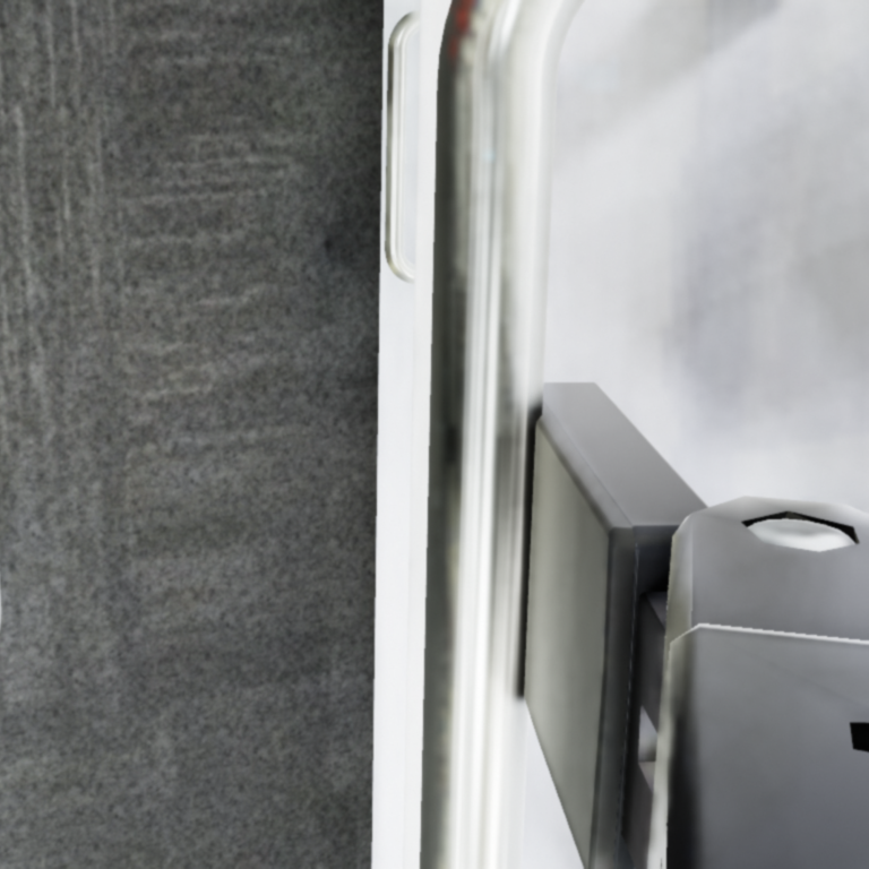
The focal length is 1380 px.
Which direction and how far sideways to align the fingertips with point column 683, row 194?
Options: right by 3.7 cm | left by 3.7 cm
right by 3.7 cm

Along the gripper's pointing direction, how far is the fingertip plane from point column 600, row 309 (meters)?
0.021 m

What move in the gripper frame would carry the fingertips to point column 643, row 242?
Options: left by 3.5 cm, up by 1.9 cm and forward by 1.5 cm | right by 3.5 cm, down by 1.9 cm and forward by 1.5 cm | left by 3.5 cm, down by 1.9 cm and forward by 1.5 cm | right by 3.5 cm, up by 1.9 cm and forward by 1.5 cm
right by 3.5 cm, up by 1.9 cm and forward by 1.5 cm

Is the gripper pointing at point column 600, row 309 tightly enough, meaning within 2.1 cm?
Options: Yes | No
No

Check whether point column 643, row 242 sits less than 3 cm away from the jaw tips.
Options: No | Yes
No

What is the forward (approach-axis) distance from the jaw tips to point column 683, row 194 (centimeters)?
1.0 cm

